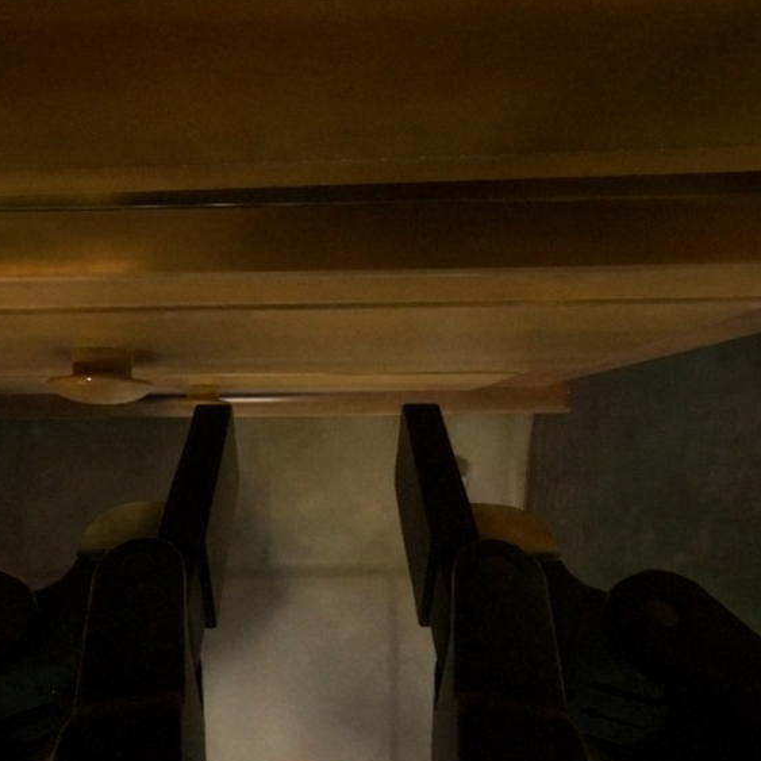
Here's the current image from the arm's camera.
> How big is the gap between the gripper tips and the surface at (x=477, y=250), in mm?
66 mm.
> how far is the surface at (x=671, y=125) away from the gripper tips
In mm, please.
84 mm.
